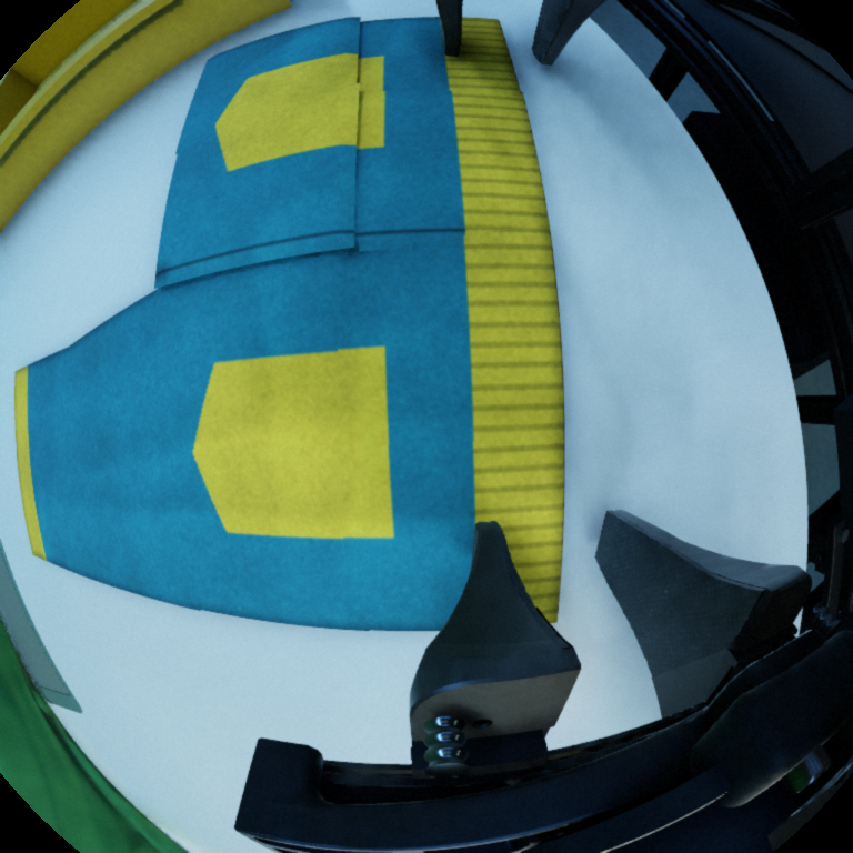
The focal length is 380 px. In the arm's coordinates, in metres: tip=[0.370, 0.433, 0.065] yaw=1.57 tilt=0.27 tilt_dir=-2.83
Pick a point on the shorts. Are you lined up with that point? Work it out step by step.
Shorts: pixel (353, 157)
Spot straight below the gripper: (546, 533)
Offset right in the image ~ -0.066 m
Offset up in the image ~ 0.140 m
Image right, in the arm's axes = (cos(yaw), sin(yaw)) = (cos(1.57), sin(1.57)) = (0.001, 1.000)
Image up, in the arm's axes = (-sin(yaw), cos(yaw)) = (-1.000, 0.001)
Move = offset right * image right + offset up * image up = -0.066 * (0.001, 1.000) + 0.140 * (-1.000, 0.001) = (-0.140, -0.066) m
New position = tip + move = (0.370, 0.433) + (-0.140, -0.066) = (0.230, 0.367) m
Length of the move = sqrt((-0.140)**2 + (-0.066)**2) = 0.155 m
Lined up (within 0.02 m)? 0.155 >= 0.02, so no
